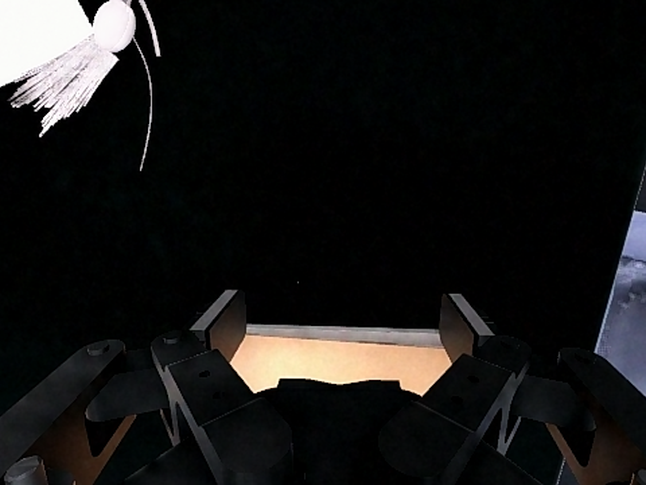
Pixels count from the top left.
**Find the depth of the spot at (183, 179).**
around 155 millimetres

**I'm trying to figure out if the spot at (252, 0) or the spot at (287, 354) is closer to the camera. Which?**
the spot at (252, 0)

**Tell me the distance from the viewpoint to the spot at (606, 205).**
around 148 millimetres

